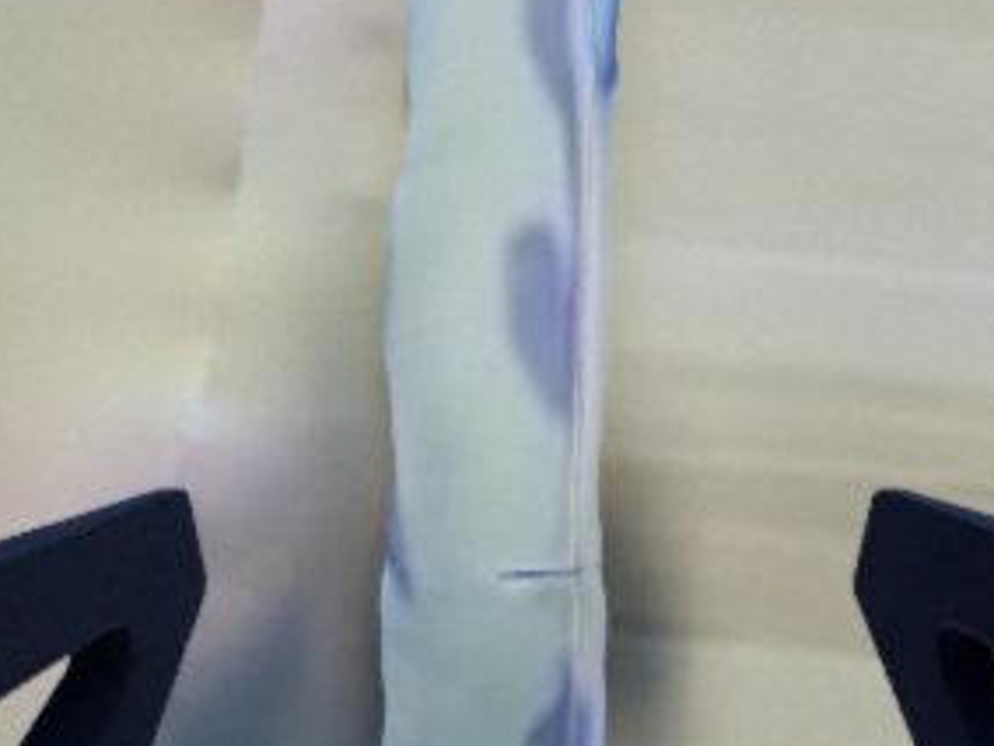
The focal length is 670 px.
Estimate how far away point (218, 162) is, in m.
0.16
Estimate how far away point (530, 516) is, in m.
0.12
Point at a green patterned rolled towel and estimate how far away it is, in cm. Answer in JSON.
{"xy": [474, 264], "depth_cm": 12.3}
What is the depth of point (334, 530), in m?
0.16
